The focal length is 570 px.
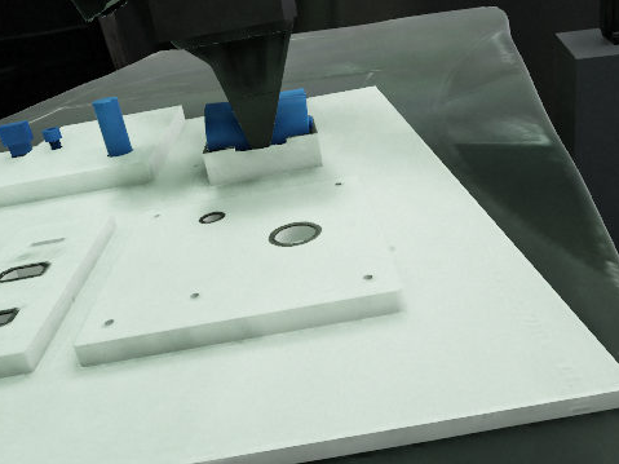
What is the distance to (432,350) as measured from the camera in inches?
6.73

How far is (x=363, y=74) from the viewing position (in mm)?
578

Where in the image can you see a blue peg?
(111, 129)

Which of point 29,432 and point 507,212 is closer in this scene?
point 29,432

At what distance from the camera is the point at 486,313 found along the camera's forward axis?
183mm

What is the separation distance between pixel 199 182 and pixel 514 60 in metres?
0.324

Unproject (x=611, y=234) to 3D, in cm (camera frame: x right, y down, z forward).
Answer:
(29.5, 0.2, 56.3)

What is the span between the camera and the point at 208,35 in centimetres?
26.3

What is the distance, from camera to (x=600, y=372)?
153 mm

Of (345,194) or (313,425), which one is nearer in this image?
(313,425)

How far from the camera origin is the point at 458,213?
248 millimetres

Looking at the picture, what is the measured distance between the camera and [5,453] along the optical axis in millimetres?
161

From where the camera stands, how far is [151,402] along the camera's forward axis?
0.559 feet

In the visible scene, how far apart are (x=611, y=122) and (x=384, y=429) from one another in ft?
1.544

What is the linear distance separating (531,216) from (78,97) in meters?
0.654

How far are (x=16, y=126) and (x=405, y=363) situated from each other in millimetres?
411

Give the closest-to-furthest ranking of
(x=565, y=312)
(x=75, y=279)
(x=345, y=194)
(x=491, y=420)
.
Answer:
(x=491, y=420) → (x=565, y=312) → (x=75, y=279) → (x=345, y=194)

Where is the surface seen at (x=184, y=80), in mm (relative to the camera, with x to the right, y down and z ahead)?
(-161, -194, 724)
